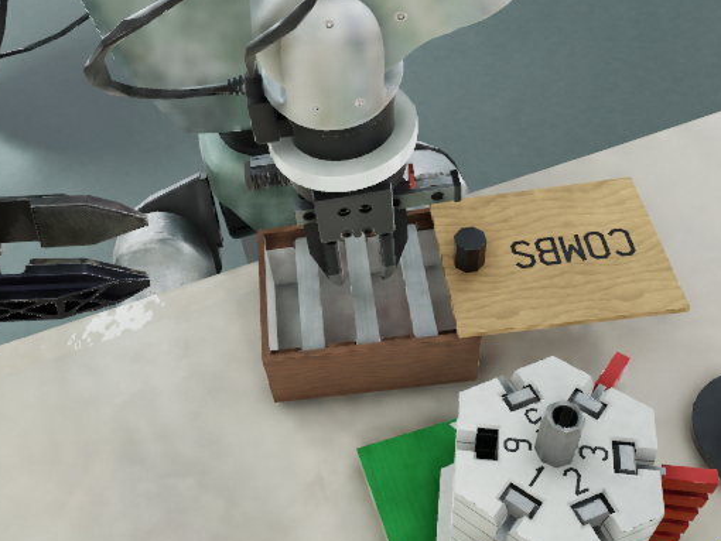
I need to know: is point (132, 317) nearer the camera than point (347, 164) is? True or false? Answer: False.
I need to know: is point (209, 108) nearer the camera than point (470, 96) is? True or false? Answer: True.
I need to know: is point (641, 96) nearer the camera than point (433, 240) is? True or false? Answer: False.
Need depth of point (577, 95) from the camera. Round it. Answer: 175 centimeters.
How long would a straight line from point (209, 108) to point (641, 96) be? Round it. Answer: 138 centimeters.
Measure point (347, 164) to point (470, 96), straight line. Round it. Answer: 149 centimeters.
